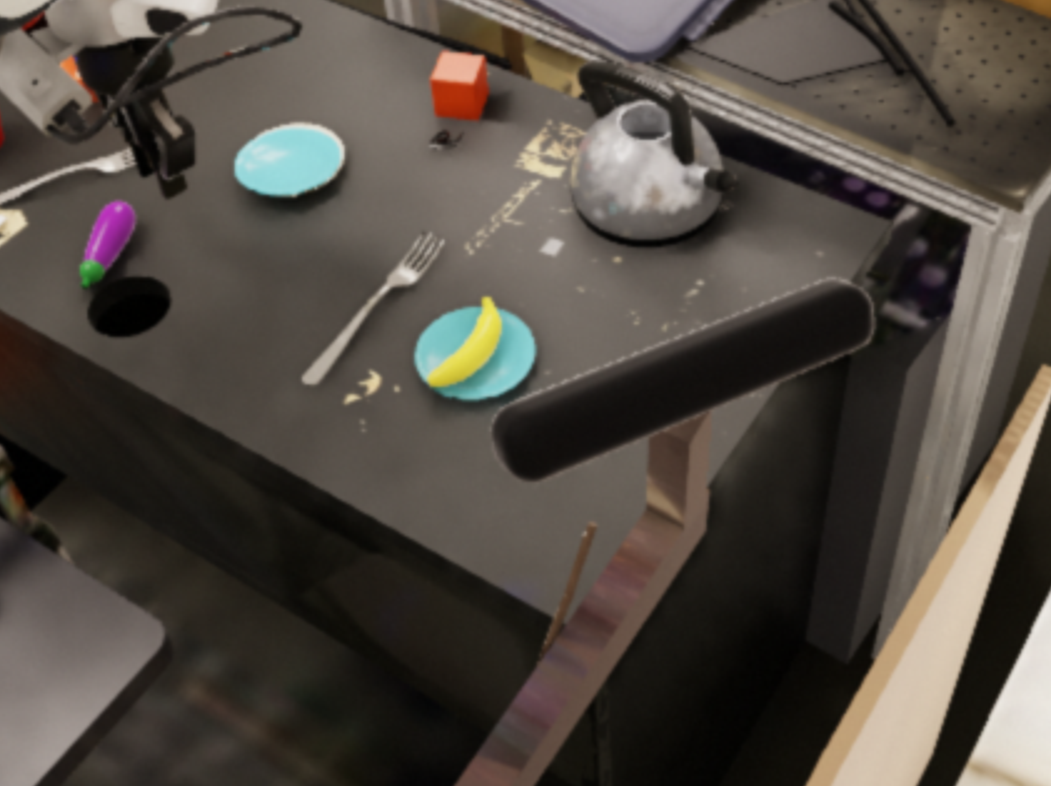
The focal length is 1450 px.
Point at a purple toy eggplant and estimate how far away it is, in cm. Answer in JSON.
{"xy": [91, 270], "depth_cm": 127.1}
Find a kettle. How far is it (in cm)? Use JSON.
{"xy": [612, 175], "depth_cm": 125.9}
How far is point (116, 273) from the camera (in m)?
1.29
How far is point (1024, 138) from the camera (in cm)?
124.6
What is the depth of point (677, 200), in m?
1.26
